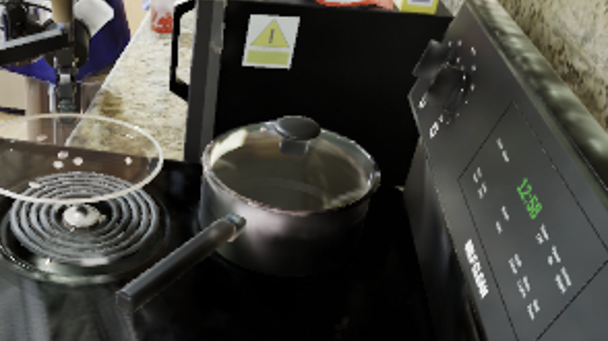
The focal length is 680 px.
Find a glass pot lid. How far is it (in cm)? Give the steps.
Pixel: (265, 160)
Edges: (205, 165), (375, 165)
Apparent size = 375 - 205 = 170 px
Real size ≈ 19.9 cm
Distance from the camera = focal length · real size / apparent size = 680 · 19.9 / 170 = 79.6 cm
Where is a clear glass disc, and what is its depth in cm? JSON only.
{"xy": [100, 147], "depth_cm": 95.9}
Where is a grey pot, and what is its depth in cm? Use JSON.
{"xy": [298, 246], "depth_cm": 72.0}
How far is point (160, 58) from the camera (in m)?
1.436
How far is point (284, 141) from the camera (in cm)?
75.8
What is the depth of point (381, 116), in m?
0.963
